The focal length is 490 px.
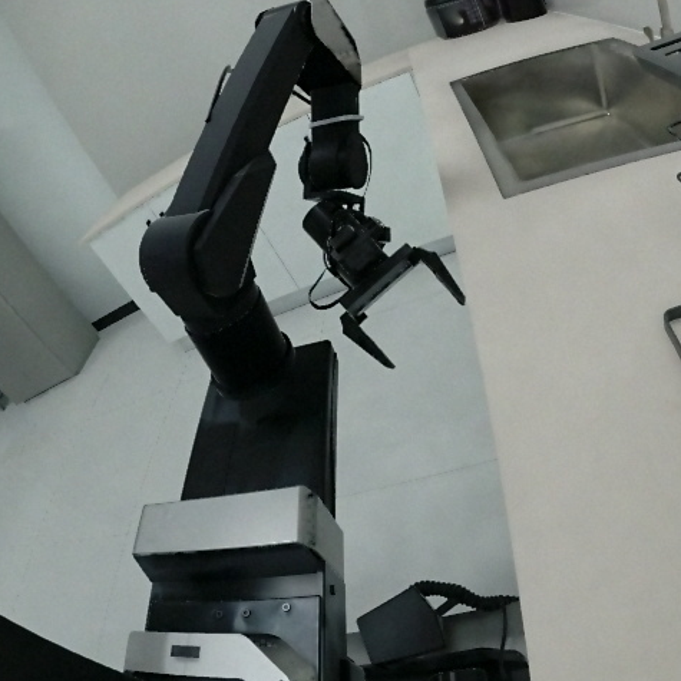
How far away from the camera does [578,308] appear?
347 mm

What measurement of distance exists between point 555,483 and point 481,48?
1.447 m

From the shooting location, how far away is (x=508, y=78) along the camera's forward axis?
3.268 ft

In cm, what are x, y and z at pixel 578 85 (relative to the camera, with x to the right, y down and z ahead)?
(55.8, -63.8, 97.5)

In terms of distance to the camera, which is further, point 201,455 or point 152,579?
point 201,455

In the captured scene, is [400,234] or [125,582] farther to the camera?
[400,234]

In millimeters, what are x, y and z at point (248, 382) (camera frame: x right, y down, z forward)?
(-86, 38, 448)

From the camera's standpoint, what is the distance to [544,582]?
0.717 ft

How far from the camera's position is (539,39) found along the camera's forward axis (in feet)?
3.635

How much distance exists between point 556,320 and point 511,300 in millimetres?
51

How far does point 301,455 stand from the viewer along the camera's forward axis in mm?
431

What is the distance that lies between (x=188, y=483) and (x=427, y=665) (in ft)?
1.863

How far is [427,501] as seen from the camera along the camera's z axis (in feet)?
3.925

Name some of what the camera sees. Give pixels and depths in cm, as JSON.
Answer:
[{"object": "cooker", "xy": [446, 6], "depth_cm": 147.3}, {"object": "small black appliance", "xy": [528, 5], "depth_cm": 139.9}]

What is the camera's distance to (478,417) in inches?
51.65

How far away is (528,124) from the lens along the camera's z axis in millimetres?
1064

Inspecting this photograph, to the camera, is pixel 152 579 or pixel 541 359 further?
pixel 152 579

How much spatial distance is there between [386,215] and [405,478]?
102.1 centimetres
